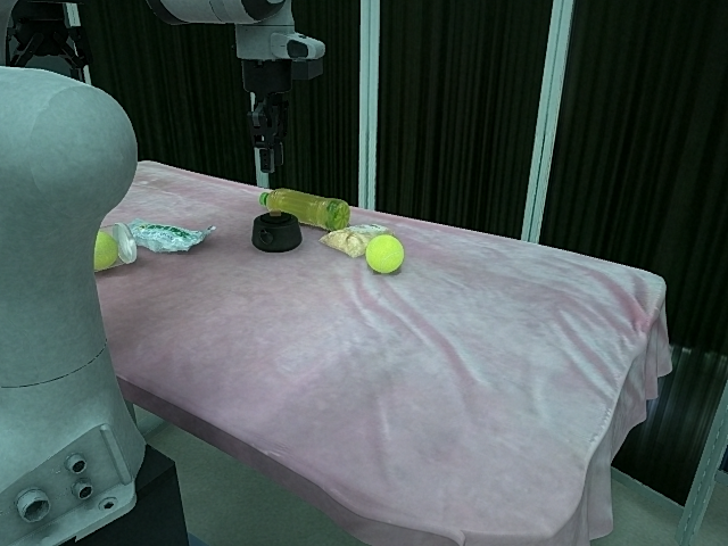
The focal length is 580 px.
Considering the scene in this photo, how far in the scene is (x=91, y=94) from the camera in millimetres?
398

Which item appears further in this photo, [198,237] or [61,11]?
[198,237]

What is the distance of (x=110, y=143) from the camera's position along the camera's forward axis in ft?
1.319

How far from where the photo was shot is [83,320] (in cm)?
50.1

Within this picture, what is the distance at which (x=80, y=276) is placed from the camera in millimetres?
483

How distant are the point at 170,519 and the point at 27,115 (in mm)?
447

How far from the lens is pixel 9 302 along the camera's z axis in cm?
45.0

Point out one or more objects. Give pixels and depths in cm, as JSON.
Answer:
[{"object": "yellow green tennis ball", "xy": [383, 249], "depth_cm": 98.8}, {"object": "black container", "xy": [284, 232], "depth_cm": 108.6}, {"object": "snack packet", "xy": [157, 237], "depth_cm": 109.6}, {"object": "beige snack bag", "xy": [354, 238], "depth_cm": 110.2}]

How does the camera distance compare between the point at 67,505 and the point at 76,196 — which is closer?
the point at 76,196

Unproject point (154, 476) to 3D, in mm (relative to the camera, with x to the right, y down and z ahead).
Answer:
(-207, 201, 576)

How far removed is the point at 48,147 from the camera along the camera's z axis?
0.373 meters

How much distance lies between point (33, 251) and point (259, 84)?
529mm

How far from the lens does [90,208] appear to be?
0.411 m

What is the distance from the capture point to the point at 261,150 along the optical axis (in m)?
0.922

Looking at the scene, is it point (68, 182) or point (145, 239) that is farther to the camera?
point (145, 239)

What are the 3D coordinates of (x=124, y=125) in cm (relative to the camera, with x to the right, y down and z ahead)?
(-17.2, -10.6, 41.9)

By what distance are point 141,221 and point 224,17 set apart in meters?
0.554

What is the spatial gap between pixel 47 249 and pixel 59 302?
0.058 meters
